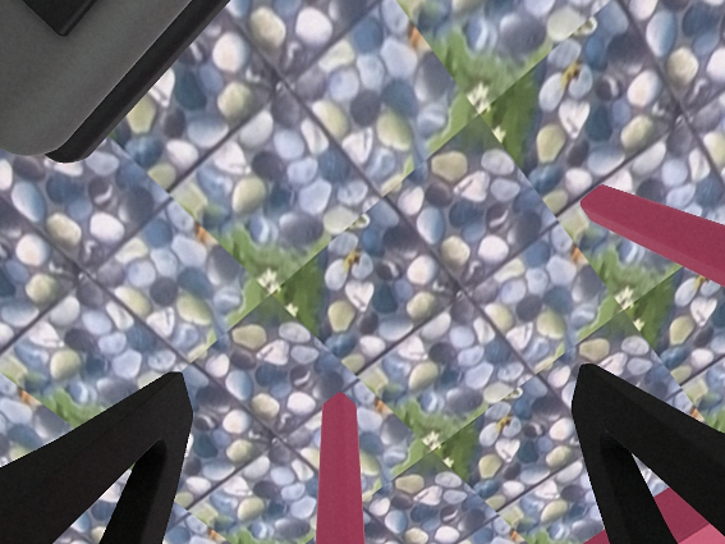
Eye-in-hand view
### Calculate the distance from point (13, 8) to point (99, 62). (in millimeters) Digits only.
73

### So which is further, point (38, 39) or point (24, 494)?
point (38, 39)

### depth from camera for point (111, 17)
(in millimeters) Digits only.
452

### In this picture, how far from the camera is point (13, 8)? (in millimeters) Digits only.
442

